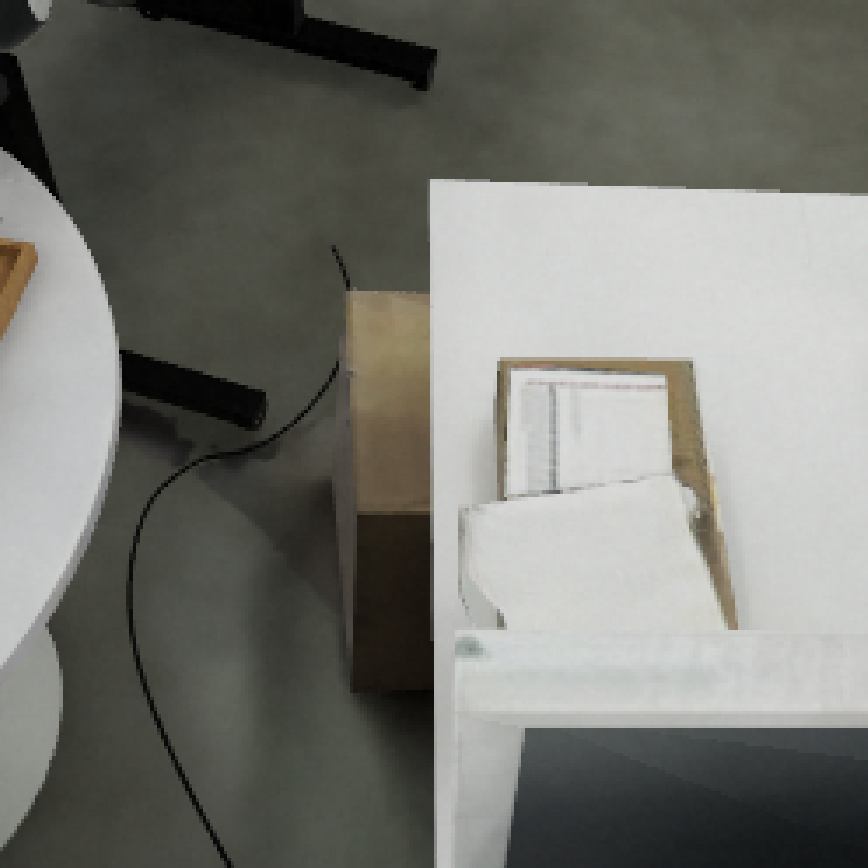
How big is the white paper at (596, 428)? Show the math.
Actual size: about 13.8 cm
Opposite edges: (507, 428), (667, 428)
Size in pixels = 667 - 507 = 160 px
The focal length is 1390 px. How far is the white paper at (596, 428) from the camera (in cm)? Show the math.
Depth = focal length * actual size / size in pixels = 1390 * 13.8 / 160 = 119.9 cm
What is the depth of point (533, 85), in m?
2.649
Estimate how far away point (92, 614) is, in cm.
192.7
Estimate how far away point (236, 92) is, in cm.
257.6
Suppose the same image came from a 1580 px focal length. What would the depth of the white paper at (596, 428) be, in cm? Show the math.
Depth = focal length * actual size / size in pixels = 1580 * 13.8 / 160 = 136.3 cm
